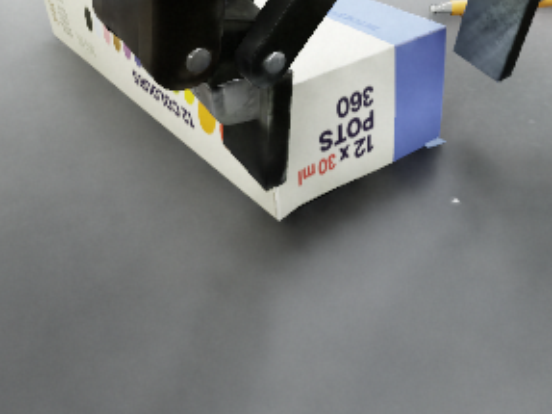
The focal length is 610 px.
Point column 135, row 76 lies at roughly 24.1 centimeters from the camera.
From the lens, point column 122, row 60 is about 24.7 centimeters away.
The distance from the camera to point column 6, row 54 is 30.7 centimeters.
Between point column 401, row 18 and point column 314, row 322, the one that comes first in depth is point column 314, row 322.
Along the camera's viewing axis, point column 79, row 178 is 21.4 centimeters out.
